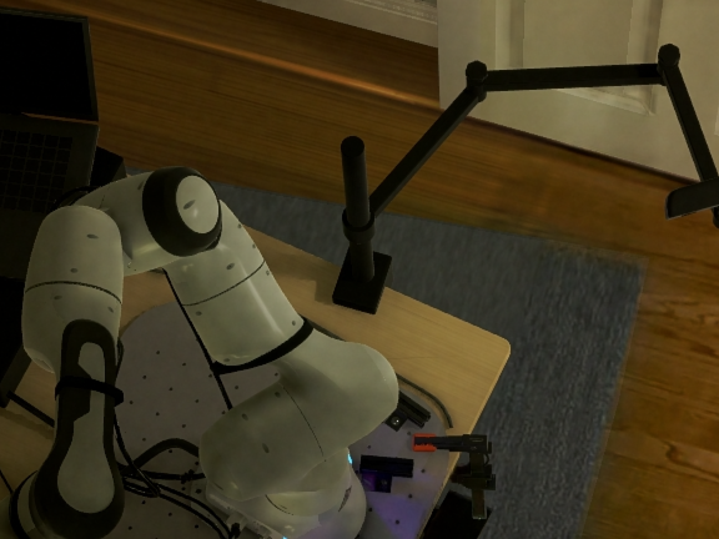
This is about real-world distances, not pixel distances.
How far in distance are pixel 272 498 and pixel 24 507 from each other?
607mm

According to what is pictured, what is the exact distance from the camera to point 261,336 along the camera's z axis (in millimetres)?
4038

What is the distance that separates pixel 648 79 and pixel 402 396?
0.516m

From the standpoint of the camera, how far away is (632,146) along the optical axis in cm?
551.4

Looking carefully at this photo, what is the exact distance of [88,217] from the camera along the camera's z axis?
387.5 cm

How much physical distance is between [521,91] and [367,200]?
3.933 feet

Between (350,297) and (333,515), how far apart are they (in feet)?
1.127

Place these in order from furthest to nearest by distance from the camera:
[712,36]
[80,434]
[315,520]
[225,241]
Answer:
[712,36]
[315,520]
[225,241]
[80,434]

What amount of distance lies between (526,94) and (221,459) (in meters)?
1.551

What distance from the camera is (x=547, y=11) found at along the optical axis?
517.0 cm

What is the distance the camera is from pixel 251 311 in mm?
4031

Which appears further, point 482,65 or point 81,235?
point 482,65

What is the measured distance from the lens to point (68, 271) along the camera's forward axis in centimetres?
383.8

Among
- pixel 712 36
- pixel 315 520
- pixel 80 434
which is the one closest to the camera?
pixel 80 434

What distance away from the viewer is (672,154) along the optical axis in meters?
5.492

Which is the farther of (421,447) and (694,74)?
(694,74)

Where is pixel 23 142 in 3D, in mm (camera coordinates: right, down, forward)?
(-441, -166, 4530)

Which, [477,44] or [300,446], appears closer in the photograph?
[300,446]

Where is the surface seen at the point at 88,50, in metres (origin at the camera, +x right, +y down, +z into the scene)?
(-0.345, -0.279, 4.401)

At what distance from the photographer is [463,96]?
4.429 meters

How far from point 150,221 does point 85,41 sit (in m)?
0.549

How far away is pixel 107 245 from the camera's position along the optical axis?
3.872 m

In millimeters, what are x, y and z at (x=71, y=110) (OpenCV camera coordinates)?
(-376, -208, 4520)
